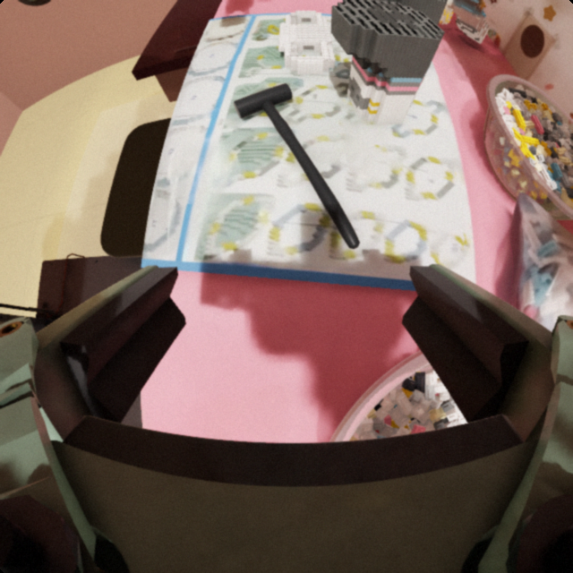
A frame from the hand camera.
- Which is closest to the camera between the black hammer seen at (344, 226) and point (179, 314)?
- Point (179, 314)
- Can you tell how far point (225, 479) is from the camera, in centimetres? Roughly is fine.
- 2 centimetres
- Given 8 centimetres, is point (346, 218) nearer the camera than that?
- No
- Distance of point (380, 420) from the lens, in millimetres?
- 146 millimetres
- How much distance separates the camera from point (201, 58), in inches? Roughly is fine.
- 10 inches
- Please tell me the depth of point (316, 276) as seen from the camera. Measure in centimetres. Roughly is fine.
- 20 centimetres
